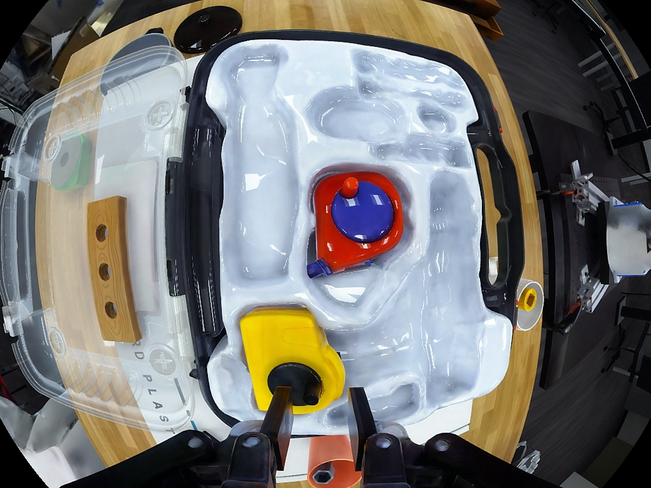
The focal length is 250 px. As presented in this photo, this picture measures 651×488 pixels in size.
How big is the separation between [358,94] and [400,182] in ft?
0.217

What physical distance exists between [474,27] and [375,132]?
0.539 metres

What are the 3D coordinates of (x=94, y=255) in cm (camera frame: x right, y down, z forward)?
(-18.4, 0.9, 14.3)

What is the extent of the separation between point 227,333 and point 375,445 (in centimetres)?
9.5

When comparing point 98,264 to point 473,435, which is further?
point 473,435

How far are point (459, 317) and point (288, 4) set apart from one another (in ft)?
1.673

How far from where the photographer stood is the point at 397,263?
14.2 centimetres

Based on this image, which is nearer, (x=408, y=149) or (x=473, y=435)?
(x=408, y=149)

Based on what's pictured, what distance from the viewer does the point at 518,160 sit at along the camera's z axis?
0.338 m

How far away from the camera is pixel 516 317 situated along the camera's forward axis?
16.0 centimetres

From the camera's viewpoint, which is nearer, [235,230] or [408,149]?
[235,230]

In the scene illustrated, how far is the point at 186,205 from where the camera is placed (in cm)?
13.3

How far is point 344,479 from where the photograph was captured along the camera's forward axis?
13.5 cm

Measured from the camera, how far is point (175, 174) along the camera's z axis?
12.5cm

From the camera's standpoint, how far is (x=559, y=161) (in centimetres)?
34.7

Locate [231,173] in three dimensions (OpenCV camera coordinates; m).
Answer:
(-0.050, -0.038, 0.125)

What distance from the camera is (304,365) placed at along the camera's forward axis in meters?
0.124
